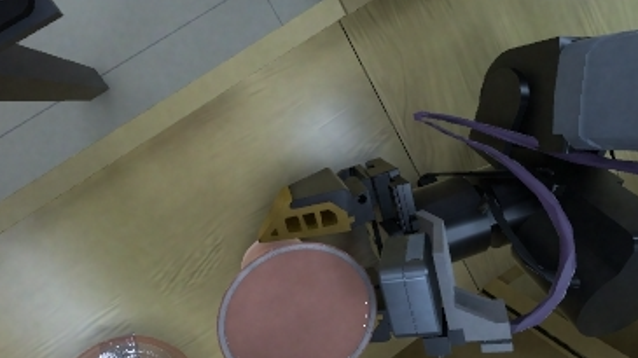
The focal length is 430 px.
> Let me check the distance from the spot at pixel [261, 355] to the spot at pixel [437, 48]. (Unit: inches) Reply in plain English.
About 9.5 inches.
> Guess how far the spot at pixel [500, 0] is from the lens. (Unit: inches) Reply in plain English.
The depth is 12.6 inches.
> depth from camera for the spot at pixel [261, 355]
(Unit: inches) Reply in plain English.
That's 9.0 inches.
